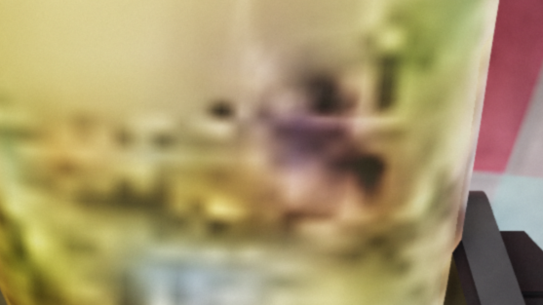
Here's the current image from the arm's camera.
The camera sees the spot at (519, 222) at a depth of 6 inches.
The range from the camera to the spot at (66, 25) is 3 inches.
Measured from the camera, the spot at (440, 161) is 3 inches away.
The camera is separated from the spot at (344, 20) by 3 inches.
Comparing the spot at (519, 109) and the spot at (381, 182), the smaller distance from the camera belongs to the spot at (381, 182).
